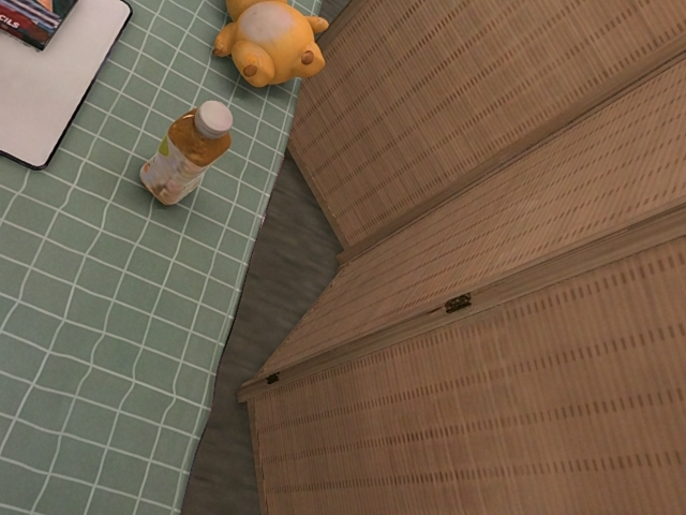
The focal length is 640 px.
The z-distance from the camera to the yellow plush toy near (266, 31) is 89.0 centimeters.
Looking at the drink bottle near (178, 145) and the spot at (288, 180), the one further back is the spot at (288, 180).
In this photo, of the spot at (306, 237) and the spot at (619, 240), the more distant one is the spot at (306, 237).
The spot at (405, 289) sits 119.0 centimeters from the camera.
Taking depth into account, the yellow plush toy near (266, 31) and the drink bottle near (178, 145) are 26.8 centimeters apart.
In camera coordinates, the spot at (385, 100) has a depth of 152.1 centimeters.
The spot at (415, 41) is at a depth of 140.2 centimeters.
In camera coordinates, the spot at (477, 477) has a depth of 90.3 centimeters.
